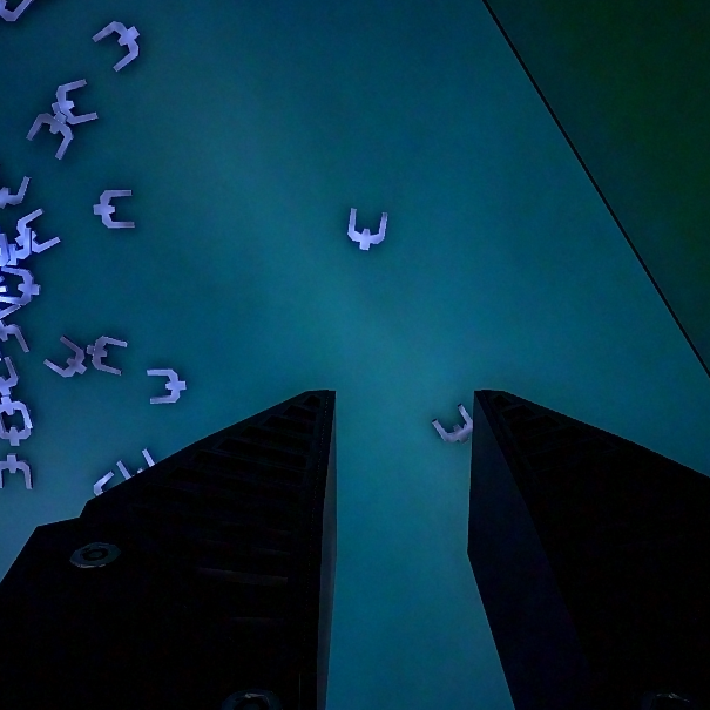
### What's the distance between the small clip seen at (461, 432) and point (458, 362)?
They're about 0.5 inches apart.

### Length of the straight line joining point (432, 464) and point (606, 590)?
Estimated: 3.5 inches.

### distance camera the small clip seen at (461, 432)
6.3 inches from the camera.

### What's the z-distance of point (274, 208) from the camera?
It's roughly 5.9 inches from the lens.

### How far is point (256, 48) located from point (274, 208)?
Somewhere around 1.1 inches.

